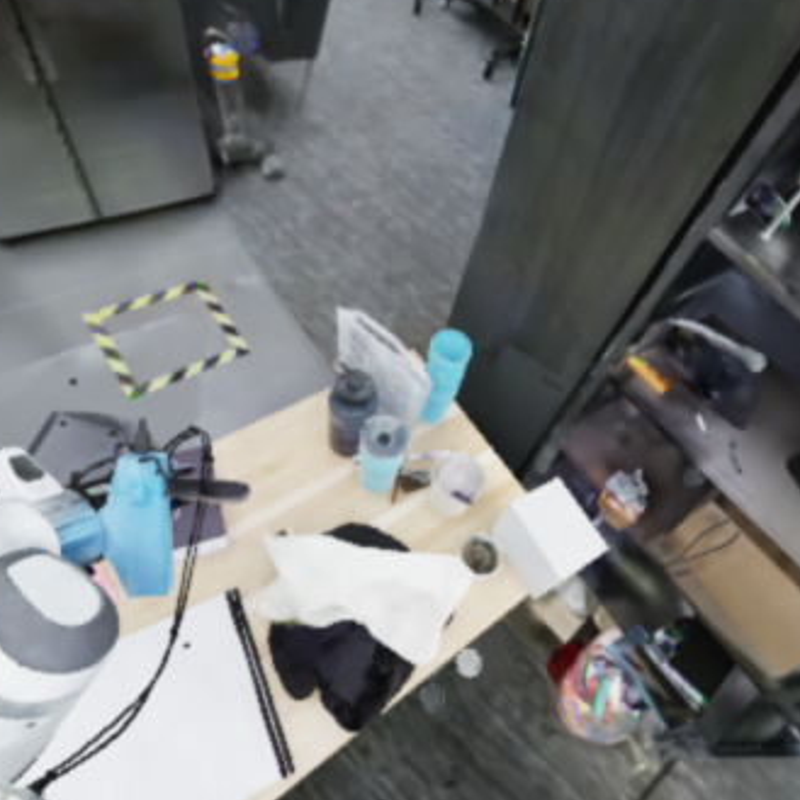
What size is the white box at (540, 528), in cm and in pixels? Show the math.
Actual size ≈ 15.8 cm
Edge pixels: (520, 498), (571, 574)
Size in the image = sqrt((571 - 520)^2 + (574 - 498)^2) = 92 px
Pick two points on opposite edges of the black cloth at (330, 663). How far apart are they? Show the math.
Actual size ≈ 22.9 cm
Edge pixels: (277, 620), (385, 707)
Size in the image = sqrt((385 - 277)^2 + (707 - 620)^2) = 139 px
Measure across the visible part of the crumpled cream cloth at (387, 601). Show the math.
Actual size ≈ 30.6 cm
Edge pixels: (275, 581), (451, 613)
Size in the image = sqrt((451 - 275)^2 + (613 - 581)^2) = 179 px
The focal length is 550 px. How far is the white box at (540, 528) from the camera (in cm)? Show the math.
Depth = focal length * actual size / size in the image = 550 * 15.8 / 92 = 94.5 cm
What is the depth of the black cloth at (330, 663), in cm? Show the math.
Depth = focal length * actual size / size in the image = 550 * 22.9 / 139 = 90.6 cm
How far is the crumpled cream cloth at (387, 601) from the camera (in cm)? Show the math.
Depth = focal length * actual size / size in the image = 550 * 30.6 / 179 = 94.0 cm
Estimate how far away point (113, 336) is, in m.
2.287
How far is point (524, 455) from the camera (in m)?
1.725
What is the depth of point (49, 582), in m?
0.416
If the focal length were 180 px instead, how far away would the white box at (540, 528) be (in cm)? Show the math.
Depth = focal length * actual size / size in the image = 180 * 15.8 / 92 = 30.9 cm
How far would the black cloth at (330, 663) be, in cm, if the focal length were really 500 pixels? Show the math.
Depth = focal length * actual size / size in the image = 500 * 22.9 / 139 = 82.4 cm
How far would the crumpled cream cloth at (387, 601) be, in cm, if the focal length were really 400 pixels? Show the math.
Depth = focal length * actual size / size in the image = 400 * 30.6 / 179 = 68.4 cm
